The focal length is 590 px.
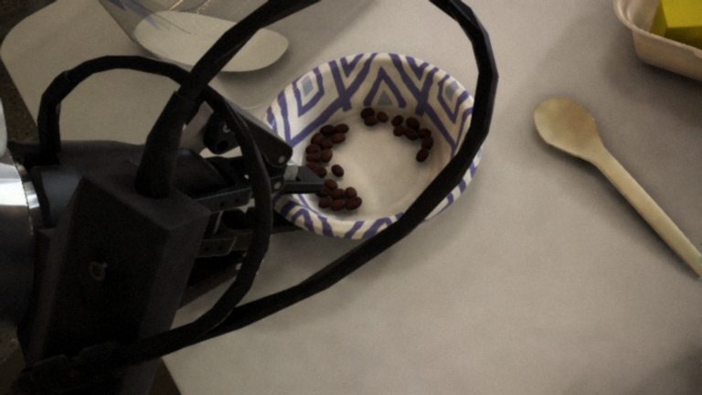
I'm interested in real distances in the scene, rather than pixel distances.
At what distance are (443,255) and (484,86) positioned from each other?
0.21m

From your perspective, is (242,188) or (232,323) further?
(242,188)

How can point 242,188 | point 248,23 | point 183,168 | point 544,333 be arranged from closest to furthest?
point 248,23 < point 183,168 < point 242,188 < point 544,333

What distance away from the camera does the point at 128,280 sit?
183mm

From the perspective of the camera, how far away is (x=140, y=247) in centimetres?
17.7

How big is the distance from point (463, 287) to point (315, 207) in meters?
0.11

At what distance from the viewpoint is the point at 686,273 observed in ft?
1.11

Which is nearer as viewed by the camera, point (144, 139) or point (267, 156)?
point (267, 156)

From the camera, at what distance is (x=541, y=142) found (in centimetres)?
40.3

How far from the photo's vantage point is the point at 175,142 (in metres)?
0.18

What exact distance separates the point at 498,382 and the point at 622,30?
11.25 inches

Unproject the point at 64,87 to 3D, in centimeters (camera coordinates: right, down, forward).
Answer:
(-10.8, -4.1, 22.3)

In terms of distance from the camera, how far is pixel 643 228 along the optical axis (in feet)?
1.17

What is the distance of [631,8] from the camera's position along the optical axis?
406 mm

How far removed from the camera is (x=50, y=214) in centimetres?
23.1

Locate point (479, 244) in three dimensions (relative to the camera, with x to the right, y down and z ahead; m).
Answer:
(0.080, 0.029, 0.369)

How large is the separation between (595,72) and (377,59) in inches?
6.21

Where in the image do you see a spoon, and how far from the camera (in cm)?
(579,129), 40.0 cm
